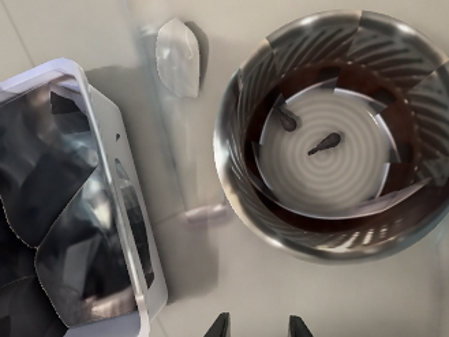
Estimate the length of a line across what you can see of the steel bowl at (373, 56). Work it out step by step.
Actual span ≈ 17.3 cm
Edges: (344, 9), (344, 266)
Span in the image = 266 − 9 = 257 px
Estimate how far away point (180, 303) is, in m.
0.25
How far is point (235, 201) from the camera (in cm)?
18.3
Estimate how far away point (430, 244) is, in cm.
23.3
